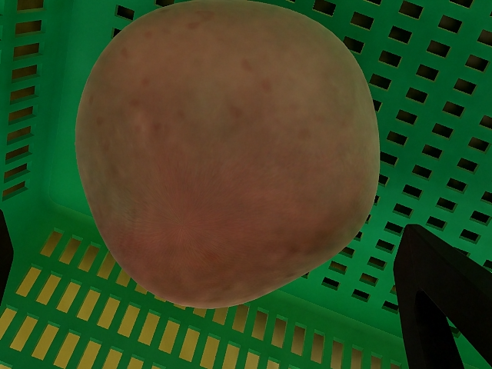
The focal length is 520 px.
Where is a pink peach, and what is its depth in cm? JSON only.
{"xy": [195, 108], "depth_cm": 10.1}
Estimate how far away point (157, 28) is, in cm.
11.0
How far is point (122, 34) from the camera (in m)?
0.117
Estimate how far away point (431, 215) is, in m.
0.178
